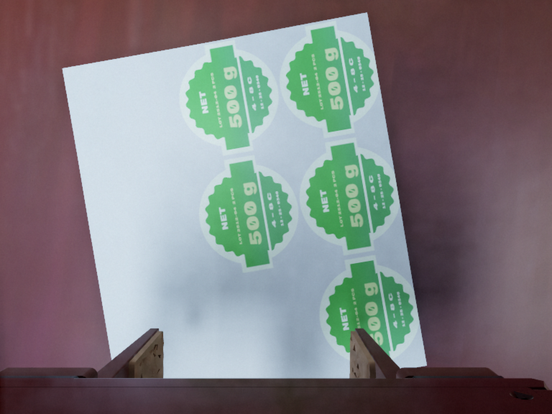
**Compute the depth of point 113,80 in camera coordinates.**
About 24.4cm.

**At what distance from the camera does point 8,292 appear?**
Point 8,292 sits about 24.8cm away.

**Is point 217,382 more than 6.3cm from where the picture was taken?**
yep

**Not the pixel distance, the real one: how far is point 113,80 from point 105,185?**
It comes to 5.4cm.

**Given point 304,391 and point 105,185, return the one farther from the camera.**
Point 105,185 is further away.

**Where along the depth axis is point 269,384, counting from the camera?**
The depth is 10.9cm.

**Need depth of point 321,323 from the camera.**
The depth is 24.2cm.

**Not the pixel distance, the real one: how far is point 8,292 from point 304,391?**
Somewhere around 20.4cm.

